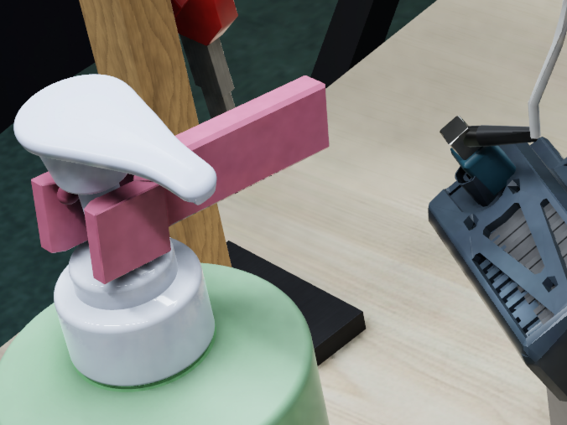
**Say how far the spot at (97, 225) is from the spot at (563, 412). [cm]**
27.0 cm

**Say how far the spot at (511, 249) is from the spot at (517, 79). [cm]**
38.0 cm

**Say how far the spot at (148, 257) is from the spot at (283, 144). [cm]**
4.9 cm

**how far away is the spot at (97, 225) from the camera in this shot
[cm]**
43.8 cm

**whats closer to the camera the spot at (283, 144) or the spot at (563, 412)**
the spot at (283, 144)

